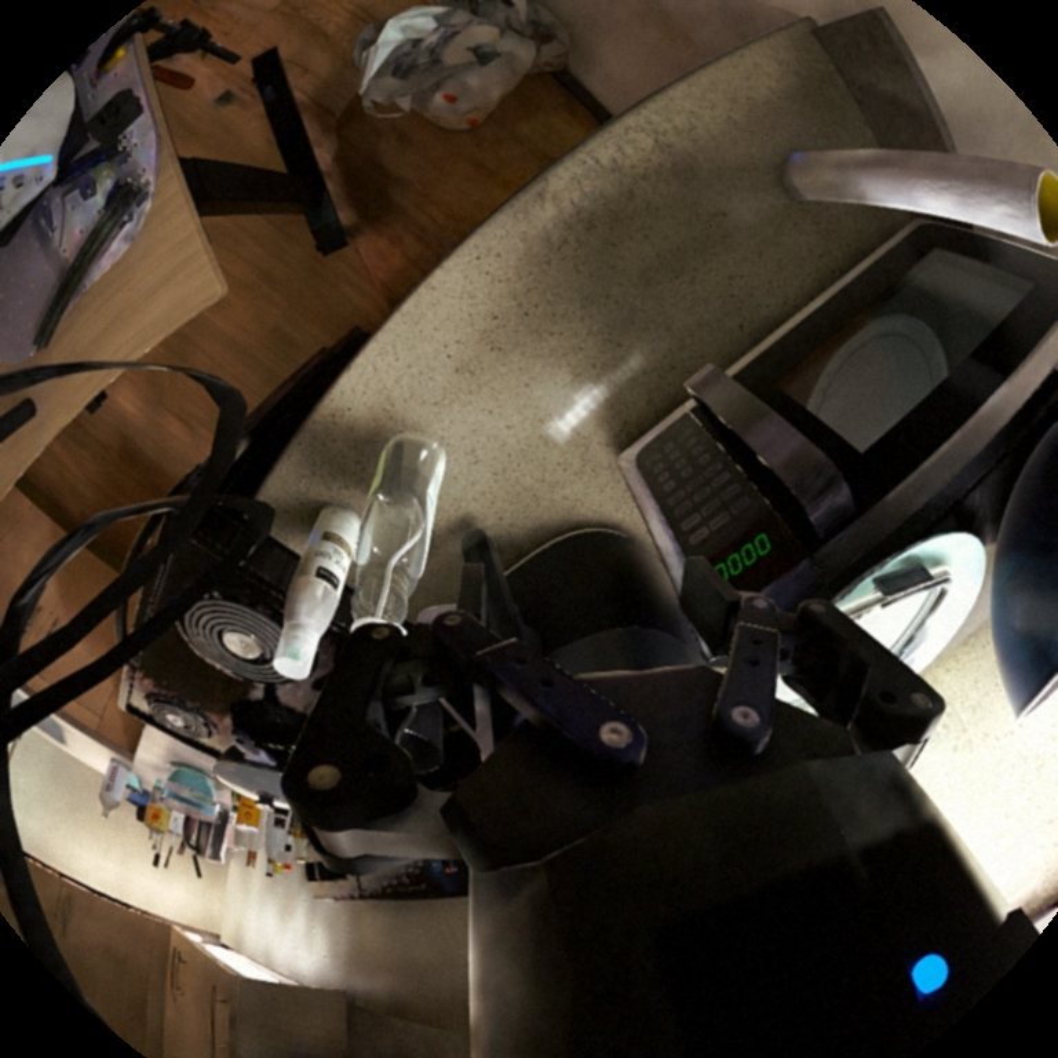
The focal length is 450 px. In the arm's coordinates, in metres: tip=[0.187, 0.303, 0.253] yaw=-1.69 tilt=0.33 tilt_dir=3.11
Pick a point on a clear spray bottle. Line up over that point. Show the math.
Clear spray bottle: at (400, 470)
Spot straight below the gripper: (522, 354)
Error right in the image ≈ -0.110 m
Error up in the image ≈ -0.070 m
Image right, in the arm's axes = (cos(yaw), sin(yaw)) = (cos(-1.69), sin(-1.69)) = (-0.119, -0.993)
Image up, in the arm's axes = (-sin(yaw), cos(yaw)) = (0.993, -0.119)
Move = error right × image right + error up × image up = -0.110 × (-0.119, -0.993) + (-0.070) × (0.993, -0.119) = (-0.056, 0.118) m
Goal = tip + move = (0.187, 0.303) + (-0.056, 0.118) = (0.131, 0.421) m
Length of the move = √((-0.056)² + 0.118²) = 0.131 m
Already lined up (within 0.02 m)? 0.131 ≥ 0.02, so no
